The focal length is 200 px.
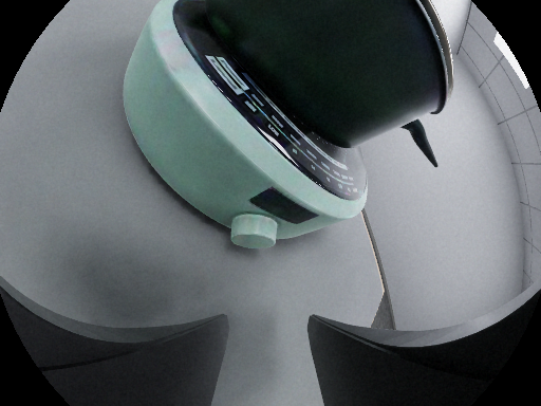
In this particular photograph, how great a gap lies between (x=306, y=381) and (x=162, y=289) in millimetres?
156

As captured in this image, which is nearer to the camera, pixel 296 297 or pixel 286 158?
pixel 286 158

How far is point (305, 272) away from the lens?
0.179 meters

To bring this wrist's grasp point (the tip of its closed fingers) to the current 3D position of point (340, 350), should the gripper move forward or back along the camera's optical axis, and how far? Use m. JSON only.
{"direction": "back", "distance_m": 0.042}

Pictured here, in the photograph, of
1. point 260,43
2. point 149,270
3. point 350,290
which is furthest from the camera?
point 350,290

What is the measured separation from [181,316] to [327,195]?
105mm

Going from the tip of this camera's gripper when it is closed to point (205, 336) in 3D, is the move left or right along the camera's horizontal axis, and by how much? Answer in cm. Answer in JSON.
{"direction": "left", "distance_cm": 2.1}

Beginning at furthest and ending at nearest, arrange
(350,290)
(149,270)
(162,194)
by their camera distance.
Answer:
(350,290) → (162,194) → (149,270)

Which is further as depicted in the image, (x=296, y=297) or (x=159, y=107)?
(x=296, y=297)

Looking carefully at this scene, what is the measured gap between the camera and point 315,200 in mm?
95

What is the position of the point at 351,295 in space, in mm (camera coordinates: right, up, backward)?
(110, -126, -232)

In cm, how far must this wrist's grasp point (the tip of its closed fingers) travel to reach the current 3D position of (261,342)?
5.3

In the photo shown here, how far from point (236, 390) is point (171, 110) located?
0.165 m

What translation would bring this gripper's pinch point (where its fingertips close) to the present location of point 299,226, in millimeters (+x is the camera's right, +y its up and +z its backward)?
(19, 45, -34)

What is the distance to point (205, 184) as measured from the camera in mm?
90

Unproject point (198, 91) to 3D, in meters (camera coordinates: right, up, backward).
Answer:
(-0.027, 0.042, -0.062)

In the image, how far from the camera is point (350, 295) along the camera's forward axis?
229 mm

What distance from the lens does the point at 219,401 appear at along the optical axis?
7.6cm

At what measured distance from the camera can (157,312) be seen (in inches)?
3.20

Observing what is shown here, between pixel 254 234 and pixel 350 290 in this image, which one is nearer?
pixel 254 234

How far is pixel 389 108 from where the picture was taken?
80mm

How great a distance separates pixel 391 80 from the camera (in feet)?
0.210

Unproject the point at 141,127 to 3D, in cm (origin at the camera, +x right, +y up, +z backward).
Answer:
(-6.8, 4.0, -8.2)

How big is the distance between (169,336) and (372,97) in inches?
4.55

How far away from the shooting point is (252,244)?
0.111m

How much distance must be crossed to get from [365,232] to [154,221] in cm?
35.5

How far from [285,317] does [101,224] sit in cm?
14.6
